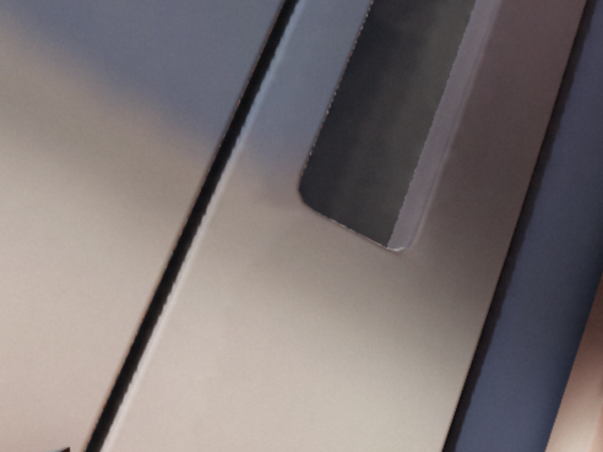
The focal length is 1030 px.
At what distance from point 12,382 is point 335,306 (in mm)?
62

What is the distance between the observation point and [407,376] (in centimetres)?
20.6

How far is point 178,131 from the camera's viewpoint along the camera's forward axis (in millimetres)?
189

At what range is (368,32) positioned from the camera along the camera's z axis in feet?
1.028

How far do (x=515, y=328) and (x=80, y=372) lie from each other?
9.8cm

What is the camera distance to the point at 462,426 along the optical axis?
0.215 meters

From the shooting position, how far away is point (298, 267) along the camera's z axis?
0.198 meters

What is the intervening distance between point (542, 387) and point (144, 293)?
0.096 meters

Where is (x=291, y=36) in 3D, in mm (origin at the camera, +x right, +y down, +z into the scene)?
(-2, -37, 204)

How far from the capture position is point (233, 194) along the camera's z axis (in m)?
0.193

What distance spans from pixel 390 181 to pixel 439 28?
0.047 metres

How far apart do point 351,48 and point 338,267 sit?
45 millimetres

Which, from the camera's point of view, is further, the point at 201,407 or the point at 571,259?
the point at 571,259

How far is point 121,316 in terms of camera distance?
181 mm

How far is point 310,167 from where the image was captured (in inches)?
11.88

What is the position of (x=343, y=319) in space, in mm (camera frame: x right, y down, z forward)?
(8, 18, 201)

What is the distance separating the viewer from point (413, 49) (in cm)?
27.6

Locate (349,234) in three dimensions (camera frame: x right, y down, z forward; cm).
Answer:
(1.0, 0.2, 20.4)

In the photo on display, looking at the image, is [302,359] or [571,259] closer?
[302,359]
